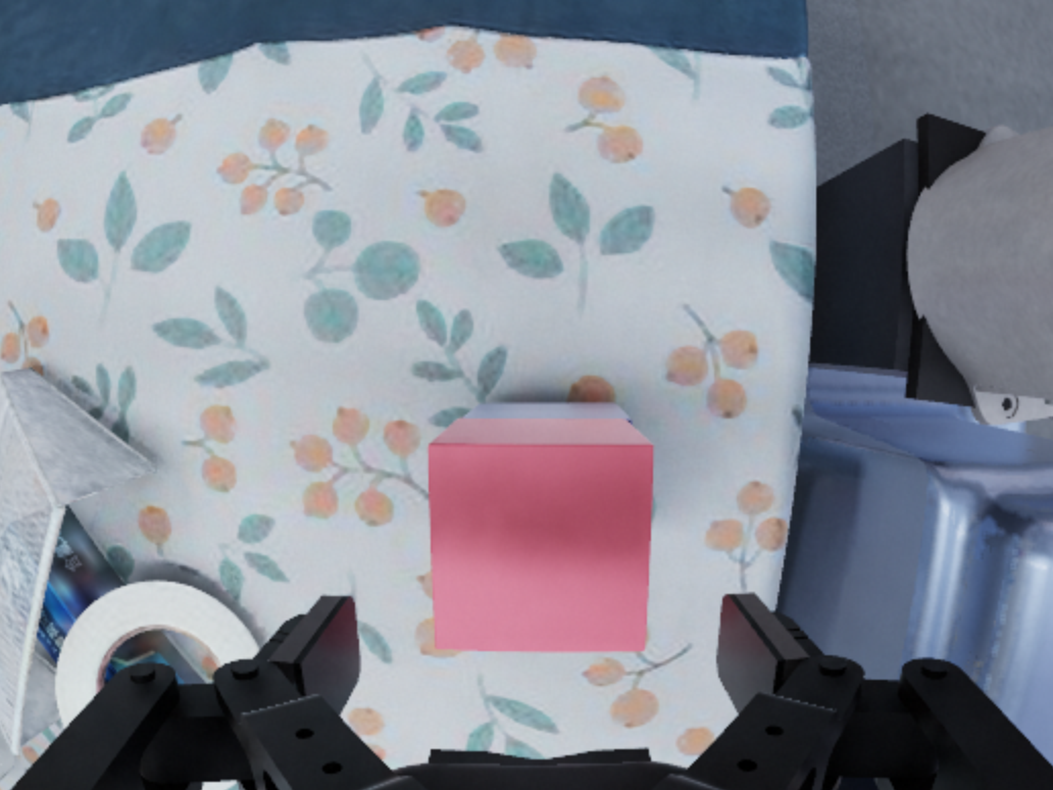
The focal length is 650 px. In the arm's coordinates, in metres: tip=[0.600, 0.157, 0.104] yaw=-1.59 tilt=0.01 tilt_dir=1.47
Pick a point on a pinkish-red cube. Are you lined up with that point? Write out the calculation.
Pinkish-red cube: at (552, 558)
Where the gripper would land: (540, 558)
Offset right in the picture ≈ 0.004 m
Offset up in the picture ≈ 0.000 m
Picture right, in the arm's axes = (cos(yaw), sin(yaw)) = (cos(-1.59), sin(-1.59)) = (-0.019, -1.000)
Picture up, in the arm's axes = (-sin(yaw), cos(yaw)) = (1.000, -0.019)
Move = offset right · picture right + offset up · picture up = 0.004 · (-0.019, -1.000) + 0.000 · (1.000, -0.019) = (0.000, -0.004) m
Target = tip + move = (0.600, 0.157) + (0.000, -0.004) = (0.600, 0.153) m
Length of the move = √(0.000² + (-0.004)²) = 0.004 m
Lined up (within 0.02 m)? 0.004 < 0.02, so yes
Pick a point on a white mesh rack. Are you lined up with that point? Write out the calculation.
White mesh rack: at (23, 513)
Where the gripper would land: (540, 558)
Offset right in the picture ≈ -0.280 m
Offset up in the picture ≈ -0.012 m, ignoring height (the point only appears above the landing spot because of the viewpoint)
Picture right, in the arm's axes = (cos(yaw), sin(yaw)) = (cos(-1.59), sin(-1.59)) = (-0.019, -1.000)
Picture up, in the arm's axes = (-sin(yaw), cos(yaw)) = (1.000, -0.019)
Move = offset right · picture right + offset up · picture up = -0.280 · (-0.019, -1.000) + (-0.012) · (1.000, -0.019) = (-0.007, 0.280) m
Target = tip + move = (0.600, 0.157) + (-0.007, 0.280) = (0.593, 0.437) m
Length of the move = √((-0.007)² + 0.280²) = 0.280 m
Lined up (within 0.02 m)? 0.280 ≥ 0.02, so no
